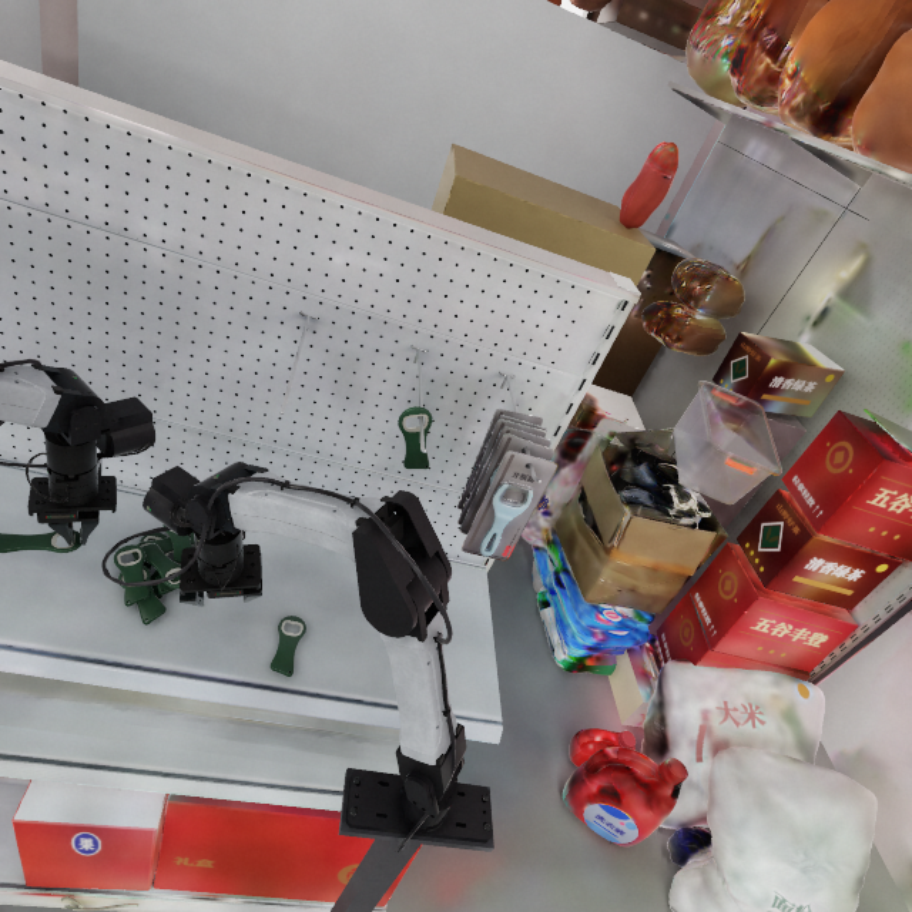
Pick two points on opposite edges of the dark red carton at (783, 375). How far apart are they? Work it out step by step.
True span ≈ 38.1 cm
Endpoints: (731, 347), (824, 397)
Span in pixels = √((824 − 731)² + (397 − 347)²) = 106 px
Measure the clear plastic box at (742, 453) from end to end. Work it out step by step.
True span ≈ 38.3 cm
Endpoints: (675, 426), (782, 469)
Span in pixels = √((782 − 675)² + (469 − 426)²) = 115 px
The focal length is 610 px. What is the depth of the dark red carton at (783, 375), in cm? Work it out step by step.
Depth = focal length × true span ÷ span in pixels = 610 × 38.1 ÷ 106 = 219.3 cm
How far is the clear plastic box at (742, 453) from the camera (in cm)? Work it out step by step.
Depth = focal length × true span ÷ span in pixels = 610 × 38.3 ÷ 115 = 203.2 cm
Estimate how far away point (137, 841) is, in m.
1.09
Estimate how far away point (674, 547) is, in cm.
202.5
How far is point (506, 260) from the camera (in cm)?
87.8
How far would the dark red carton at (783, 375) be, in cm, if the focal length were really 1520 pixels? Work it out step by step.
Depth = focal length × true span ÷ span in pixels = 1520 × 38.1 ÷ 106 = 546.3 cm
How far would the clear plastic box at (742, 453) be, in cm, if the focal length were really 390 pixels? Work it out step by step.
Depth = focal length × true span ÷ span in pixels = 390 × 38.3 ÷ 115 = 129.9 cm
